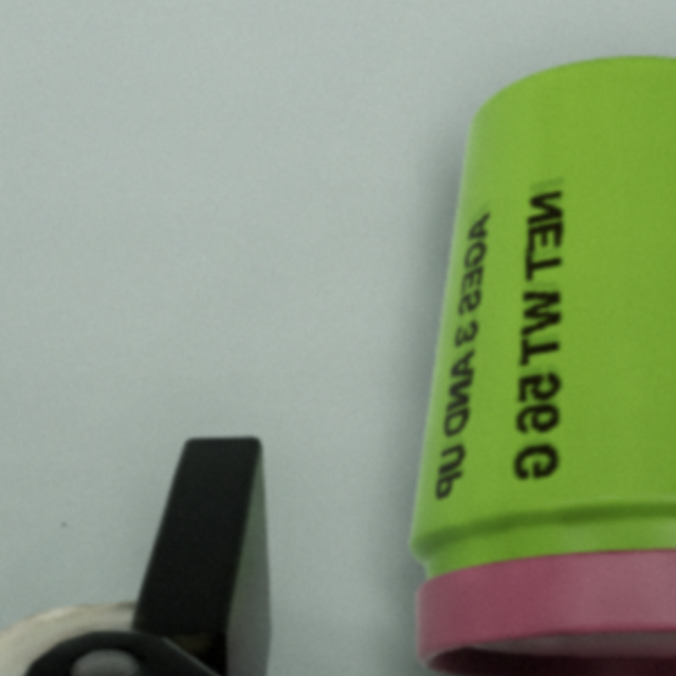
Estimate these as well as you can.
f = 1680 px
Tell me if the lime green container at (614,201) is nearer to the camera than 9 centimeters. (Y/N) N
closer to camera: the point at (320,205) or the point at (218,576)? Pretty sure it's the point at (218,576).
Find the distance between the point at (443,192) and the camera. Answer in centimeters. Looks like 20.2 centimeters.
Distance, the lime green container at (614,201) to the point at (443,192), in centimeters? 4.1 centimeters or so.
